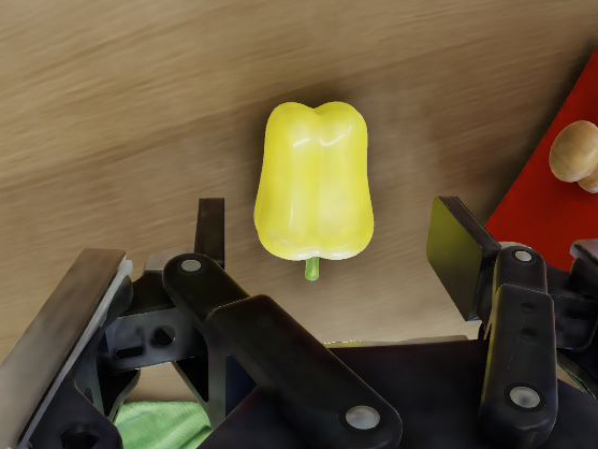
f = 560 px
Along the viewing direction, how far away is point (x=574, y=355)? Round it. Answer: 5 inches
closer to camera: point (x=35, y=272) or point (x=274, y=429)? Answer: point (x=274, y=429)
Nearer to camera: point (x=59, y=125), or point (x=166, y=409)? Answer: point (x=59, y=125)
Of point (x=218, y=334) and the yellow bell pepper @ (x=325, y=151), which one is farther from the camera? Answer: the yellow bell pepper @ (x=325, y=151)
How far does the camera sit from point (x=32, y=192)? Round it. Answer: 9 inches
